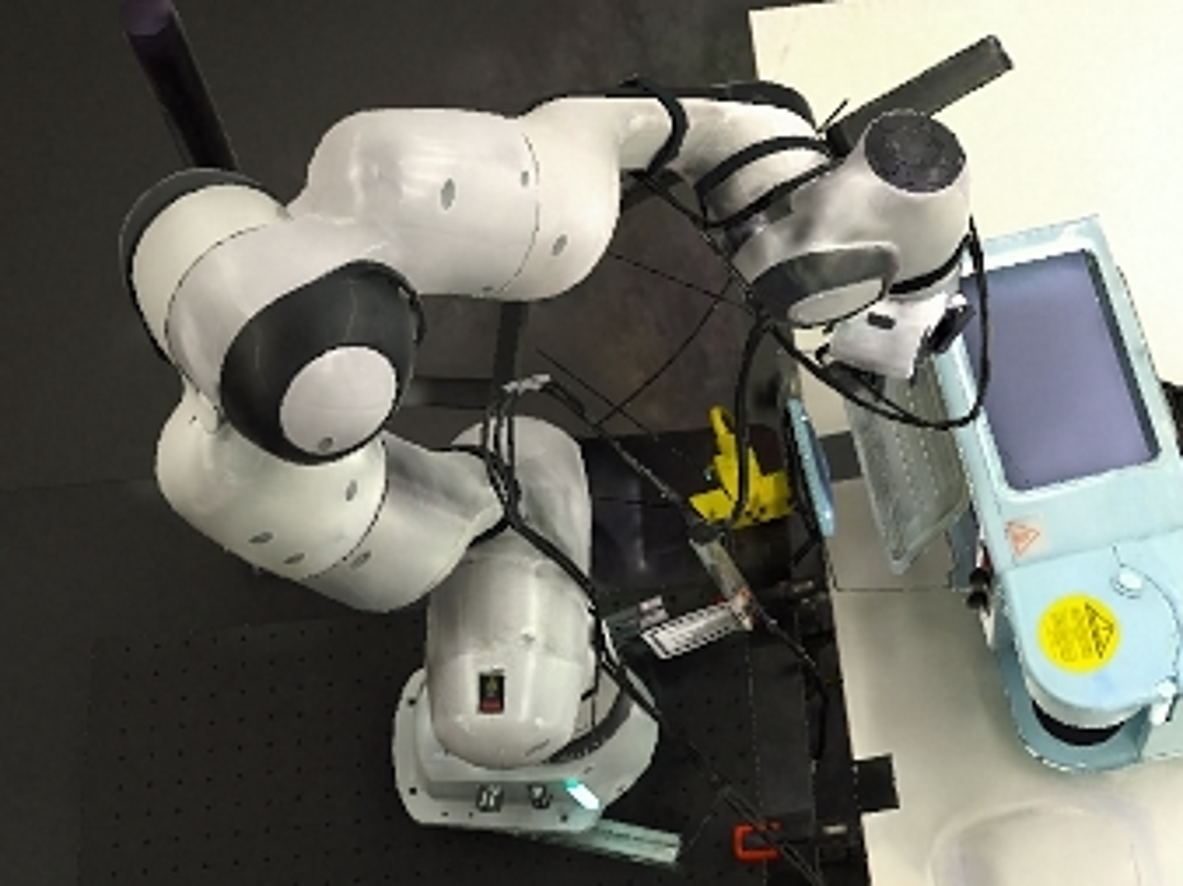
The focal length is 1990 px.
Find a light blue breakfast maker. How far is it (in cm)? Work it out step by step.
Pixel: (1125, 562)
Edge pixels: (833, 582), (1182, 466)
Apparent size = sqrt((1182 - 833)^2 + (582 - 466)^2) = 368 px
Actual size: about 31.8 cm
Depth = focal length * actual size / apparent size = 1990 * 31.8 / 368 = 172.0 cm
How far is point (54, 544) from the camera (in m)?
1.834
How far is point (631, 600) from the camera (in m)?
1.801
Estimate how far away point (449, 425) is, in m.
2.771
